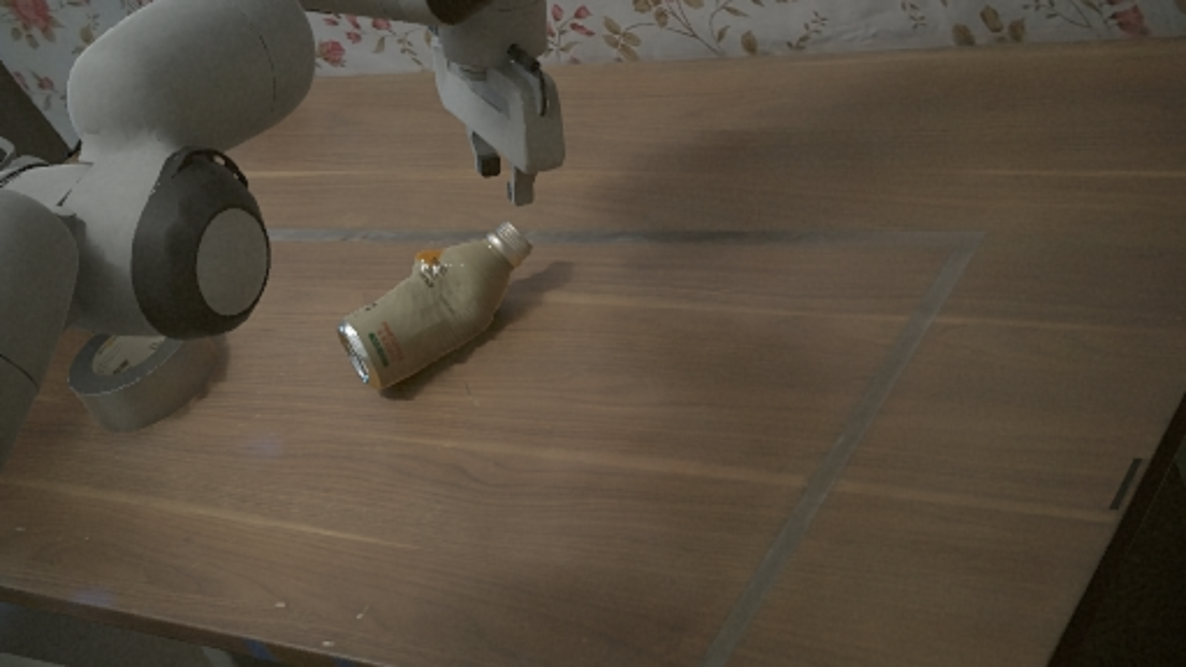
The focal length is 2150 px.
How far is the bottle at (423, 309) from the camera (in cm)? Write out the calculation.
Physical span ≈ 18.2 cm
Opposite edges: (350, 359), (527, 240)
Span in the image = sqrt((527 - 350)^2 + (359 - 240)^2) = 213 px
Depth = focal length * physical span / span in the image = 2150 * 18.2 / 213 = 183.7 cm
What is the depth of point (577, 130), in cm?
203.5
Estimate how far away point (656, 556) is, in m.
1.507
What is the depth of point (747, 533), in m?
1.486
